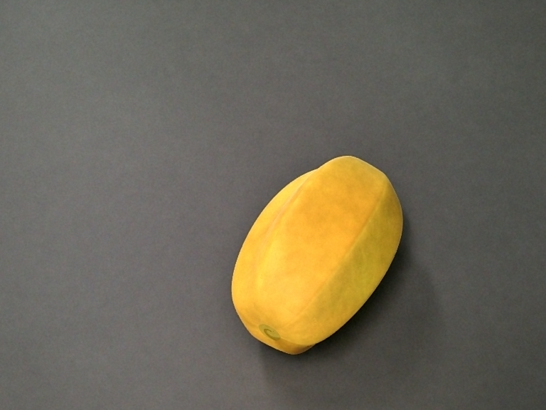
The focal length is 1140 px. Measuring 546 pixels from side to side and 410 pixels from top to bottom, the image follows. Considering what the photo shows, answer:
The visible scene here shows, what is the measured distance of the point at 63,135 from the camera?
0.525 meters

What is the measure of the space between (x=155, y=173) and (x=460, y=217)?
135 mm

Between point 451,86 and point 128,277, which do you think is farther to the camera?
point 451,86

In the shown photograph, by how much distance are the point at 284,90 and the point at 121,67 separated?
8.2cm

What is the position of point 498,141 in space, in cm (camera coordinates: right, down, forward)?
(9.9, -2.8, 49.9)

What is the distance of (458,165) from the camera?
492 mm

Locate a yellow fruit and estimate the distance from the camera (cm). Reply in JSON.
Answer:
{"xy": [288, 281], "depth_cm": 40.3}

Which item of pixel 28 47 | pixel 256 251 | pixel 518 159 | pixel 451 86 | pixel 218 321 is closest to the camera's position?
pixel 256 251

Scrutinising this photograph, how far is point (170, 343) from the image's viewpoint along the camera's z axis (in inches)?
17.50

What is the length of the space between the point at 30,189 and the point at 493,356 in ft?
0.705

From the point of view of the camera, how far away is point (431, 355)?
431 millimetres

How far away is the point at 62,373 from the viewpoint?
17.32 inches

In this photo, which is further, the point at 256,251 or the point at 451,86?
the point at 451,86

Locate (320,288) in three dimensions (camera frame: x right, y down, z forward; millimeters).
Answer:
(17, 30, 404)

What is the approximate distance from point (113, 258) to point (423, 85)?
0.164 metres

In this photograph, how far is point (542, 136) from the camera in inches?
19.62

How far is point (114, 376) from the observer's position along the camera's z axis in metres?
0.437

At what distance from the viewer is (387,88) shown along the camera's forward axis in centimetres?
52.6
